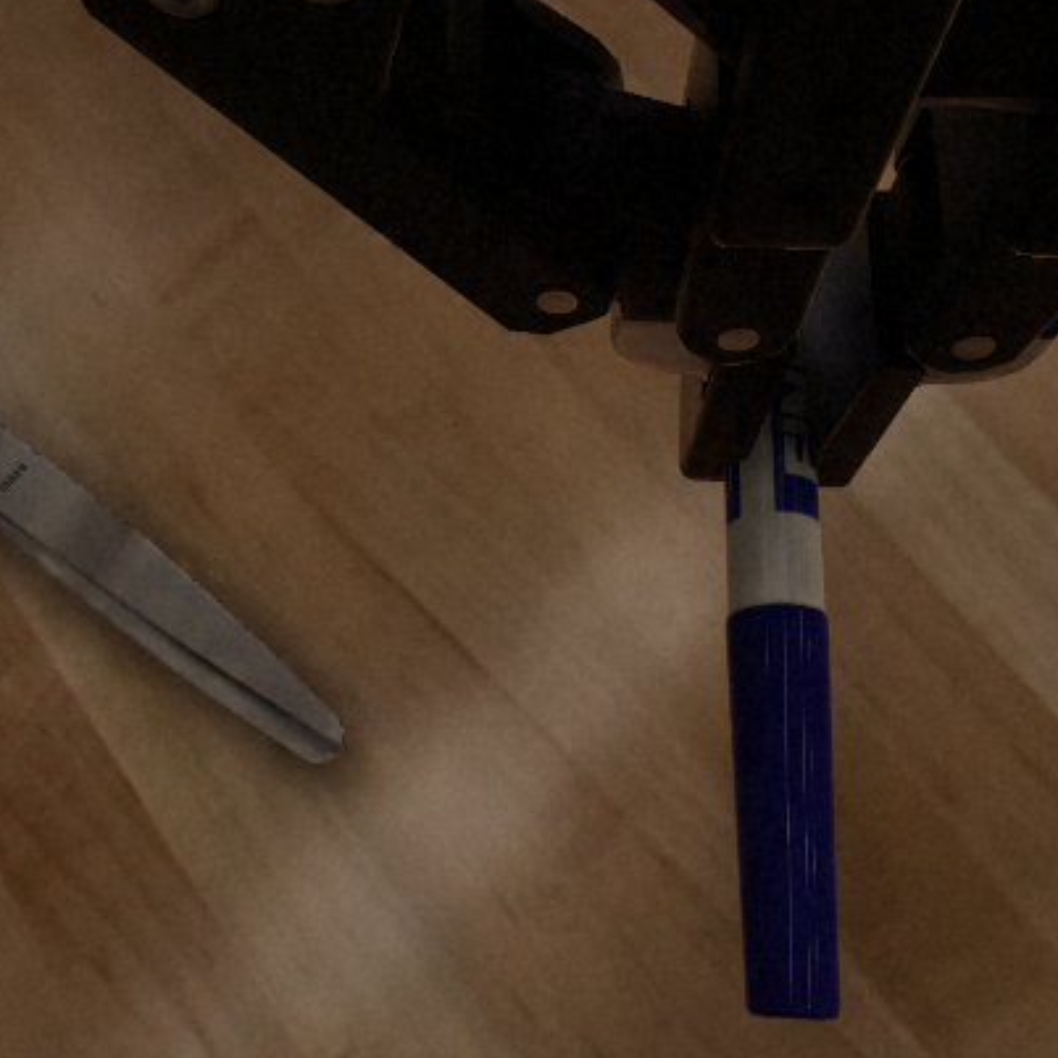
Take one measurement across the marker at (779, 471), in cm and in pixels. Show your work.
Physical size: about 1.1 cm
Endpoints: (724, 475), (815, 470)
Apparent size = sqrt((815 - 724)^2 + (475 - 470)^2) = 91 px
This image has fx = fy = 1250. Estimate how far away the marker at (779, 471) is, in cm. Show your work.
Distance from the camera = focal length * physical size / apparent size = 1250 * 1.1 / 91 = 15.1 cm
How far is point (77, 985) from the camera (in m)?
0.204
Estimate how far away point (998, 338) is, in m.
0.119
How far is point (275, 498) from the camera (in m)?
0.229
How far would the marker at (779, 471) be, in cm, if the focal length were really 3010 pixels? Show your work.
Distance from the camera = focal length * physical size / apparent size = 3010 * 1.1 / 91 = 36.4 cm
